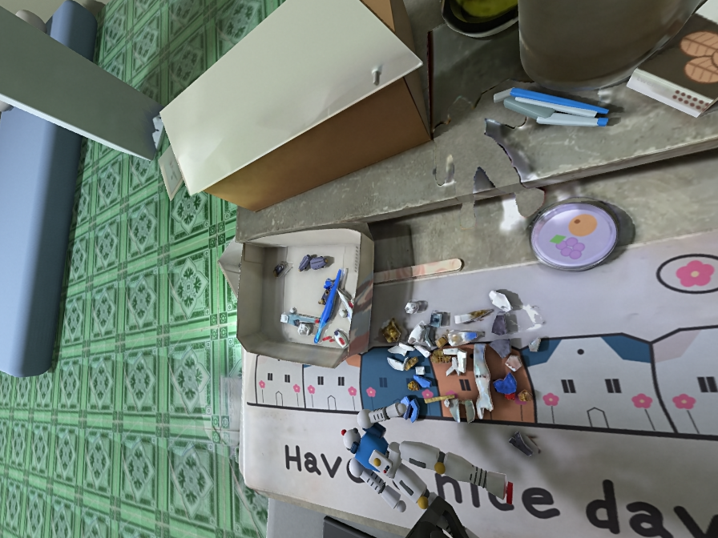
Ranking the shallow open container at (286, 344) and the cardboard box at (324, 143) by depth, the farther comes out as the shallow open container.
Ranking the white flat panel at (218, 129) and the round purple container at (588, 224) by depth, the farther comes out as the white flat panel.
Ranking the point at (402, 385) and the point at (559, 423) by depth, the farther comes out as the point at (402, 385).
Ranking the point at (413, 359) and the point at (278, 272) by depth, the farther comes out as the point at (278, 272).
